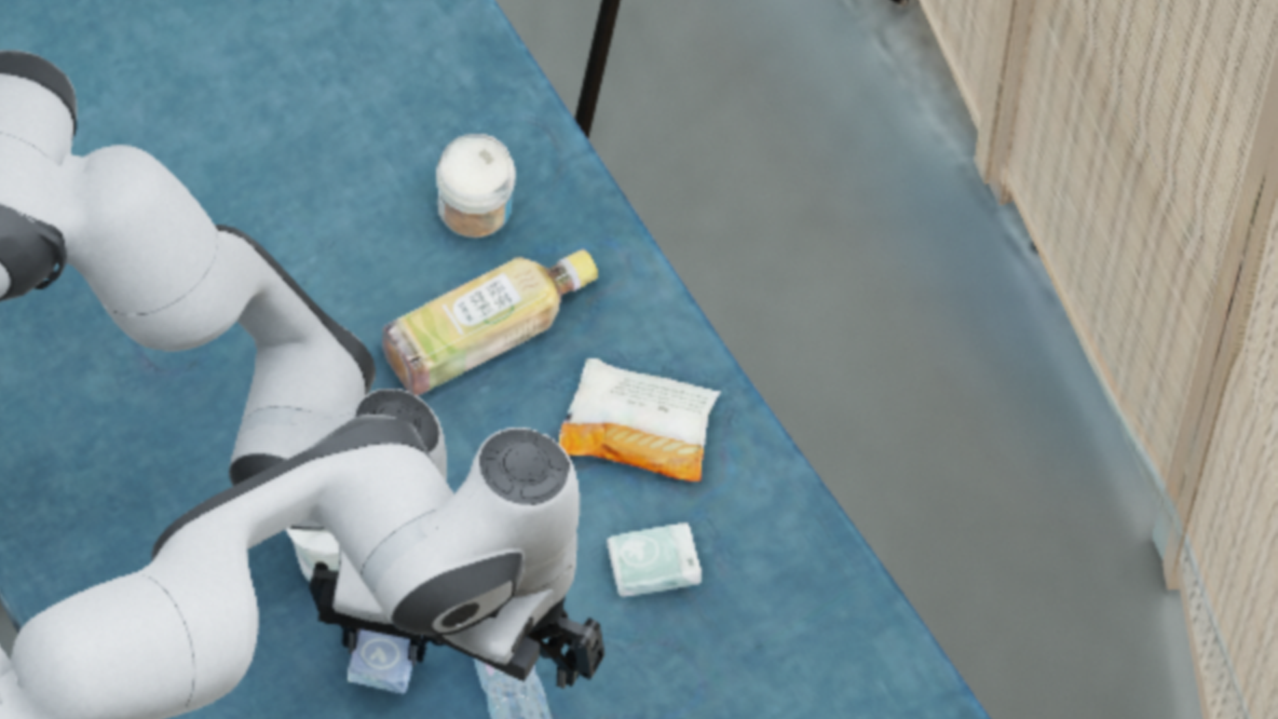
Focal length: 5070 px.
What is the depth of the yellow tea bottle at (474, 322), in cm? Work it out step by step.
Real size ≈ 19.1 cm
Edge pixels: (390, 366), (576, 270)
Size in the image = √((576 − 390)² + (366 − 270)²) = 209 px
Depth = focal length × real size ÷ size in the image = 5070 × 19.1 ÷ 209 = 463.3 cm
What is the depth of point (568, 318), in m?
4.664
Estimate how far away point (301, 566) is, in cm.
454.3
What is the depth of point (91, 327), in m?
4.656
